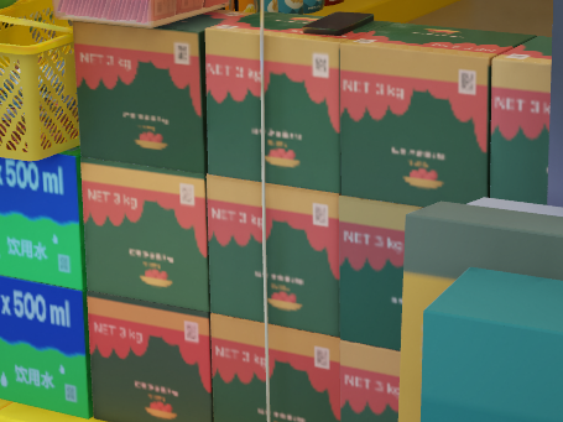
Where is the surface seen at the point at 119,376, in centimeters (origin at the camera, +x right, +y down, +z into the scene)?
(-32.1, 32.8, 364.0)

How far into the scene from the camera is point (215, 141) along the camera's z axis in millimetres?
3379

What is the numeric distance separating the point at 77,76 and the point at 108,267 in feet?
1.250

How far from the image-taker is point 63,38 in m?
3.466

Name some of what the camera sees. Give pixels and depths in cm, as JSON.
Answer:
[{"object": "black phone", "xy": [332, 24], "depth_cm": 329.6}, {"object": "green carton", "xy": [444, 104], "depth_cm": 310.4}, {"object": "yellow plastic basket", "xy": [17, 38], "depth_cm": 378.4}]

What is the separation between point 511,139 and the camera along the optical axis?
3.055 meters

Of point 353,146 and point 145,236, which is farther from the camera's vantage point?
point 145,236

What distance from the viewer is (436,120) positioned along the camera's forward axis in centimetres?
312.0

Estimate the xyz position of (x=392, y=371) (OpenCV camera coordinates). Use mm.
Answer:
(199, 288, 3294)

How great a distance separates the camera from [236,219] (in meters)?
3.401

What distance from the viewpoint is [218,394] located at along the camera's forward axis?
3.527 metres

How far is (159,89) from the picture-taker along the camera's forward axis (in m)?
3.411

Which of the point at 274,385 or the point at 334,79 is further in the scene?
the point at 274,385

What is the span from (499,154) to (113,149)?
2.646 feet

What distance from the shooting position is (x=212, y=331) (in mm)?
3496

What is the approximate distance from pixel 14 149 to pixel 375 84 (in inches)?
30.96

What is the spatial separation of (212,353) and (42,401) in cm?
44.6
